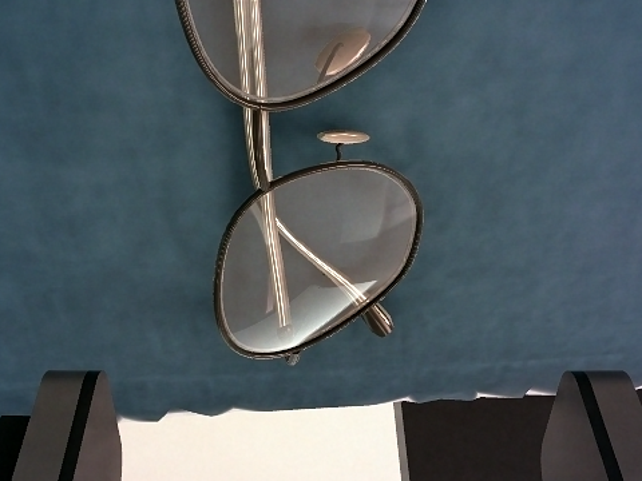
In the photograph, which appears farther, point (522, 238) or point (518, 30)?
point (522, 238)

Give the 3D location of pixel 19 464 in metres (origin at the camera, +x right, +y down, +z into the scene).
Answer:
(-0.033, 0.024, 0.097)

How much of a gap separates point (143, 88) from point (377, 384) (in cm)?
10.8

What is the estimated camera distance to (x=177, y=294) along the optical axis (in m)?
0.223

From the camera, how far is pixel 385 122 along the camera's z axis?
0.628 feet

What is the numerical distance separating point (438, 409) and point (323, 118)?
27.8cm

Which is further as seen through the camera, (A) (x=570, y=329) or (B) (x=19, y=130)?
(A) (x=570, y=329)

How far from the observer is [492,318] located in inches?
9.08

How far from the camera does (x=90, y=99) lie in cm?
18.6

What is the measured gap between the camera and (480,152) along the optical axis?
0.197 meters

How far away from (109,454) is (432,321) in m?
0.130

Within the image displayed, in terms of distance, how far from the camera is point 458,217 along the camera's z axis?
20.9 cm

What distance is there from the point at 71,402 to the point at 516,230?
133 millimetres

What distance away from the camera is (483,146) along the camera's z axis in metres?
0.196

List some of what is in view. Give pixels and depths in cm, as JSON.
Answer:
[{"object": "eyeglasses", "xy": [324, 225], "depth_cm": 18.5}]

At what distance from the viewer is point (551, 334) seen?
23.5 cm

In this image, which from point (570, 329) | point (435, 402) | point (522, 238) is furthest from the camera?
point (435, 402)

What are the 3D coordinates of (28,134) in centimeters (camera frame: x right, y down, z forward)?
(-6.3, -2.3, 19.1)
